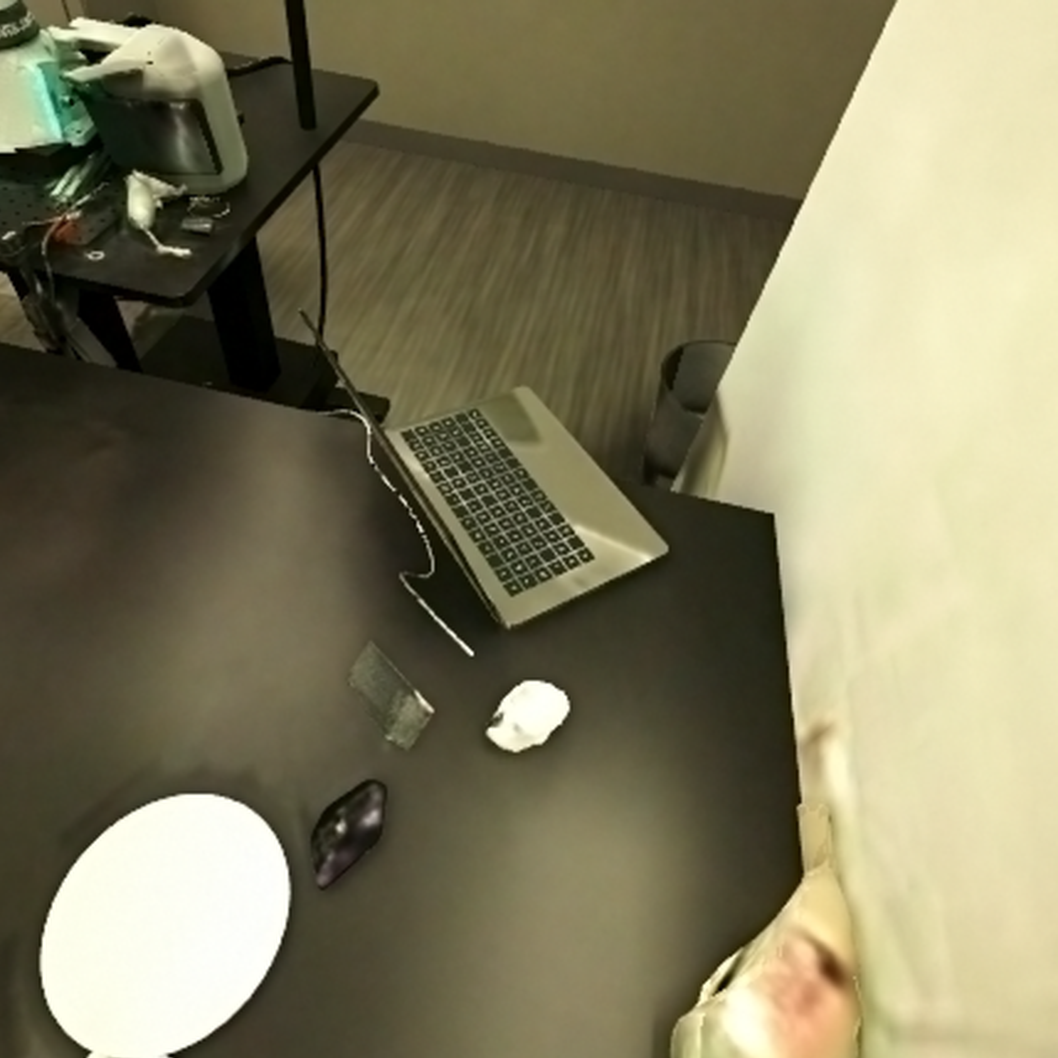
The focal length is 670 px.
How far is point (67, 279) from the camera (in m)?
0.809
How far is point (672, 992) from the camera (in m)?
0.498
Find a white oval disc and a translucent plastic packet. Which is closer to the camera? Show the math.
White oval disc: pixel (220, 891), depth ≈ 50.6 cm
Translucent plastic packet: pixel (390, 696), depth ≈ 61.6 cm
Compare the depths: 50.6 < 61.6
Closer to the camera: white oval disc
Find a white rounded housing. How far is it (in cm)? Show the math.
Position in the image: (181, 82)
Edge pixels: (92, 120), (228, 83)
Size in pixels = sqrt((228 - 92)^2 + (120 - 83)^2) = 141 px
Physical size ≈ 17.0 cm
Depth = focal length * physical size / size in pixels = 670 * 17.0 / 141 = 80.8 cm
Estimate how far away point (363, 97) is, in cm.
120.4
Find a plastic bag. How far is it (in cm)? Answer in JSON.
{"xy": [778, 1024], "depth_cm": 42.9}
